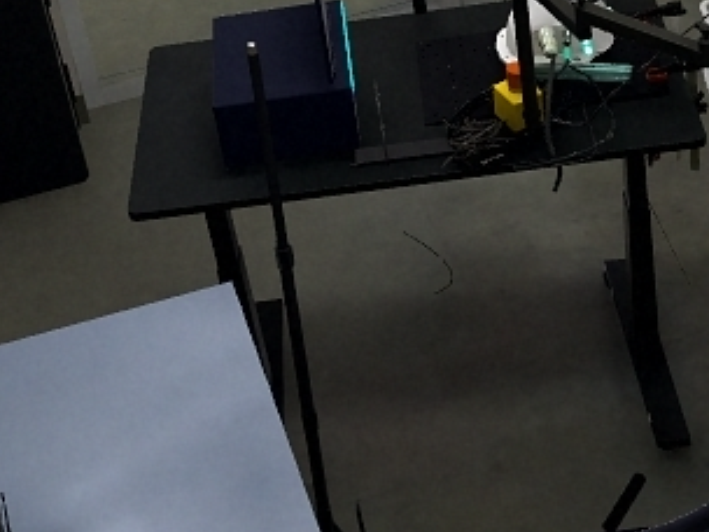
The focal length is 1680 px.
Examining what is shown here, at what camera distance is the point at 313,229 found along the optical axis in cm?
424.7

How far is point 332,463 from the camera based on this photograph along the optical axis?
3575mm

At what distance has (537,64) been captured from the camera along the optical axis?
3.130 m

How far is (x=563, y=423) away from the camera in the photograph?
11.712 feet

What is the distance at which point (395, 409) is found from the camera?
3678 millimetres

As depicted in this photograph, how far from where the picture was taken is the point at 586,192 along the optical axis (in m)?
4.214

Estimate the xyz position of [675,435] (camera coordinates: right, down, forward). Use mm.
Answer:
(649, 342, 3403)

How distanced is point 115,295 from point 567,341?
1128mm

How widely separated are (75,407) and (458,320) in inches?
53.94

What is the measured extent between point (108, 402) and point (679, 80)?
121.5cm

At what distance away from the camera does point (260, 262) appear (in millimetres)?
4169

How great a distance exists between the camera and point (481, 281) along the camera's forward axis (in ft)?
13.089

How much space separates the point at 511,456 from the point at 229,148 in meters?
0.945

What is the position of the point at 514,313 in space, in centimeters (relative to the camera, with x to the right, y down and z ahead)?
(36.8, 11.0, 387.8)

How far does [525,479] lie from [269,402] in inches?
38.25

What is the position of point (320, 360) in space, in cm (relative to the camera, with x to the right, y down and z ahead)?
(-7.6, 21.3, 384.3)

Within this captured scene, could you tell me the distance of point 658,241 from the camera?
4016mm

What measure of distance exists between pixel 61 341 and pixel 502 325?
1307mm
